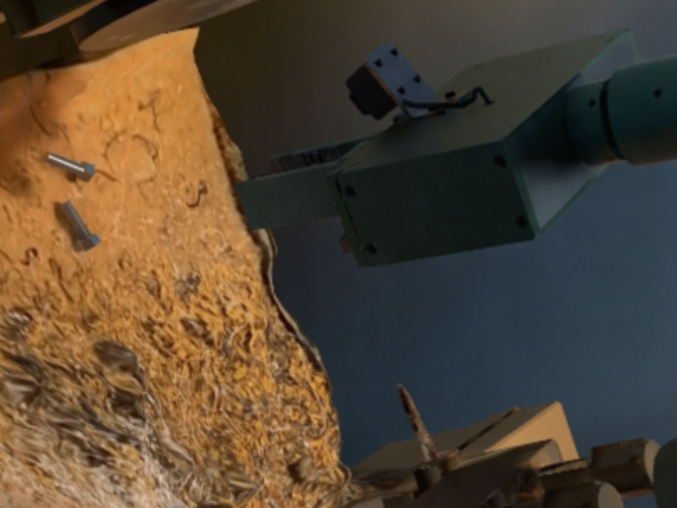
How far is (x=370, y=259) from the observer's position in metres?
0.778

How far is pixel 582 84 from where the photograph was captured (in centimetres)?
78.3

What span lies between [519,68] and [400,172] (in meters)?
0.118

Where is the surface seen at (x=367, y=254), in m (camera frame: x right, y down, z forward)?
(0.012, 0.000, 0.778)

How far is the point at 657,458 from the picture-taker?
7.06 inches

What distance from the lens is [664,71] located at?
75.0cm

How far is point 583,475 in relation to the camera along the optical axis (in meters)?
0.712

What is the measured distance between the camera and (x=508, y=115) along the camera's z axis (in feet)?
2.496

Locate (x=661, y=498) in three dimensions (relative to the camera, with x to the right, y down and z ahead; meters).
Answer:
(0.033, 0.025, 0.187)

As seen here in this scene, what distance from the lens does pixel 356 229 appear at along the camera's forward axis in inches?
30.52

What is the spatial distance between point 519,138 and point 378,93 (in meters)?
0.102

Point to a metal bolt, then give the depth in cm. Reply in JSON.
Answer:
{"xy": [79, 227], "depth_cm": 94.1}

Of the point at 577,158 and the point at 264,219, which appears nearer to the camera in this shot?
the point at 577,158

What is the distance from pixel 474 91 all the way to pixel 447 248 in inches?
3.07

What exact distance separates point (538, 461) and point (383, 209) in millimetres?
124

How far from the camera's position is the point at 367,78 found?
0.817 m

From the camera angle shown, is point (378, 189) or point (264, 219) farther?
point (264, 219)
